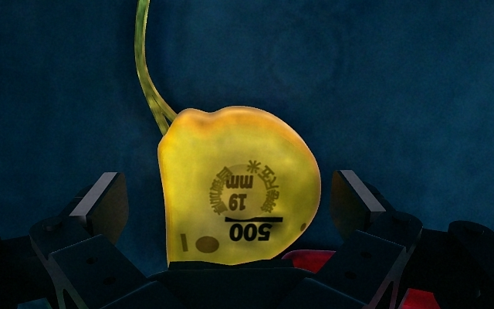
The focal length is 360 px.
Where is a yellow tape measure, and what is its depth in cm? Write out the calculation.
Pixel: (228, 216)
Edges: (162, 189), (320, 180)
Size in the image = √((320 − 162)² + (189 − 180)²) = 158 px
Actual size ≈ 6.4 cm
Depth = focal length × actual size ÷ size in the image = 360 × 6.4 ÷ 158 = 14.6 cm
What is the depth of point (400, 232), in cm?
10.1
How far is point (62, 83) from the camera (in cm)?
16.0
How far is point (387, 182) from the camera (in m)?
0.185
